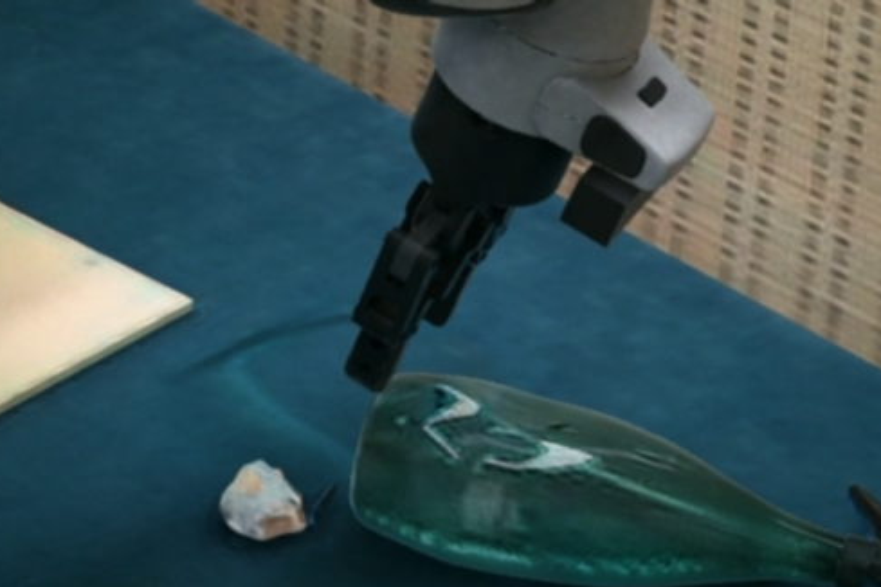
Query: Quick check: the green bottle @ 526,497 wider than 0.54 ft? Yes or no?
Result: no
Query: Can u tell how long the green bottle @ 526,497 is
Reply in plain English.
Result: Physically, the green bottle @ 526,497 is about 0.8 ft in length.
